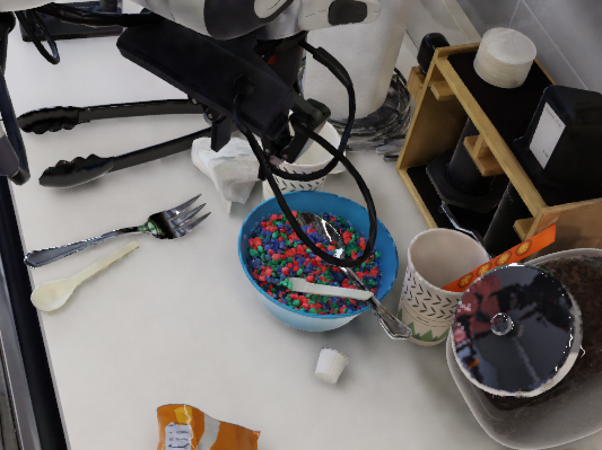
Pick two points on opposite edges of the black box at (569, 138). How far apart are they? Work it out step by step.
Actual size ≈ 10.3 cm
Opposite edges: (546, 185), (594, 91)
Size in the image = sqrt((594 - 546)^2 + (185 - 91)^2) = 106 px
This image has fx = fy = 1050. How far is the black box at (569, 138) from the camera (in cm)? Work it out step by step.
Distance from the camera = focal length * actual size / size in the image = 1050 * 10.3 / 106 = 102.0 cm
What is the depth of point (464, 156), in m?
1.209
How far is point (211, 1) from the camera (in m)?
0.630
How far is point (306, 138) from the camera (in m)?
0.842
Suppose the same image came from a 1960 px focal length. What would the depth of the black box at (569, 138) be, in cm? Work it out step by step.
Distance from the camera = focal length * actual size / size in the image = 1960 * 10.3 / 106 = 190.5 cm
